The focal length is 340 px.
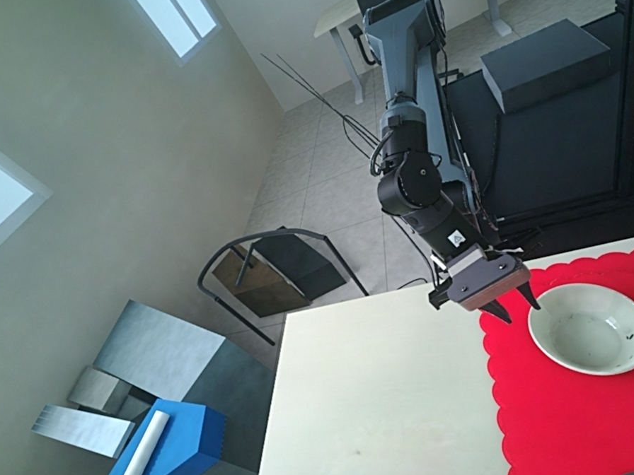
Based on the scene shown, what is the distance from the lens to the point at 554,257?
0.573 meters

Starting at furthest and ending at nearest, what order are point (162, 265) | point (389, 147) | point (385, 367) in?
point (162, 265) → point (385, 367) → point (389, 147)

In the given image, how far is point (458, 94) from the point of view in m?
1.076

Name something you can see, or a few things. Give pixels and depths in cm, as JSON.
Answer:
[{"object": "bowl", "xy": [572, 321], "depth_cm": 48.8}, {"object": "small grey block", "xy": [96, 391], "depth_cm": 128.2}, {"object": "black box", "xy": [522, 82], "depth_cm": 83.5}]

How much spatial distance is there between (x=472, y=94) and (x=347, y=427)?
1000 millimetres

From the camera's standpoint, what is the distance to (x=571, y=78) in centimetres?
80.9

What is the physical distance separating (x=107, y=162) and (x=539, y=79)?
1926 millimetres

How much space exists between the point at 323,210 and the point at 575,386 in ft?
6.409

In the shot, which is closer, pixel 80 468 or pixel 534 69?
pixel 534 69

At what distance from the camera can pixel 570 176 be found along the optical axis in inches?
26.44

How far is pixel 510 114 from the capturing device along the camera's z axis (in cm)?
88.4

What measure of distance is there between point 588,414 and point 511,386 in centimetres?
8.6

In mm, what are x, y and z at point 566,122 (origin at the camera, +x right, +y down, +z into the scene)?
(581, -268, 770)

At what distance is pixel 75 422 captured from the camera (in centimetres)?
112.8

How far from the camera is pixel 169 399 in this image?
1096mm

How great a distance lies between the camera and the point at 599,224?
825mm

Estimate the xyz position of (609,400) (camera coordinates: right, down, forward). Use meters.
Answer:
(0.369, 0.205, 0.420)

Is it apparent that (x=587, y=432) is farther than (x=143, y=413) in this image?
No
